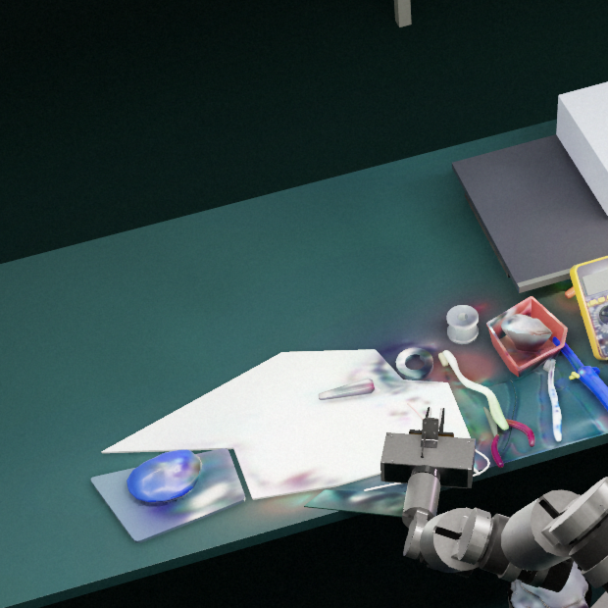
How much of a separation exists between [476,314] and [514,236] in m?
0.18

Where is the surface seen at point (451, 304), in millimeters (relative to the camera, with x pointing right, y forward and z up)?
(287, 2792, -1)

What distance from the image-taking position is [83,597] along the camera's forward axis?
10.645ft

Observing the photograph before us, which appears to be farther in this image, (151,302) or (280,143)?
(280,143)

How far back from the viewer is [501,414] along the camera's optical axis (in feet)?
8.47

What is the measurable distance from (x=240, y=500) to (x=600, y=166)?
0.93m

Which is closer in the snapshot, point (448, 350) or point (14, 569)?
point (14, 569)

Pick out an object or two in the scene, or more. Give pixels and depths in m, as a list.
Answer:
- grey spool [464,315]: 2.719 m
- grey rectangular plate [218,489]: 2.545 m

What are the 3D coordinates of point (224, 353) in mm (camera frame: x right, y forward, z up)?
(-153, 2764, -95)

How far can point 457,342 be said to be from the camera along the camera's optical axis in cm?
272.3

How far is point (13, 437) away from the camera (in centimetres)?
267.7

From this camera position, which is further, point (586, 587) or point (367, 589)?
point (367, 589)

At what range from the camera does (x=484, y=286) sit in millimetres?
2814

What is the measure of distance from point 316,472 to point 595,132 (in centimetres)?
85.5

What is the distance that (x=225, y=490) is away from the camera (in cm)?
254.3

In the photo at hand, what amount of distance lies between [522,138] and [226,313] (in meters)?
0.77

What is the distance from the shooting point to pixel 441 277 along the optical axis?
2842 mm

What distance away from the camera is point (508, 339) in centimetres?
271.6
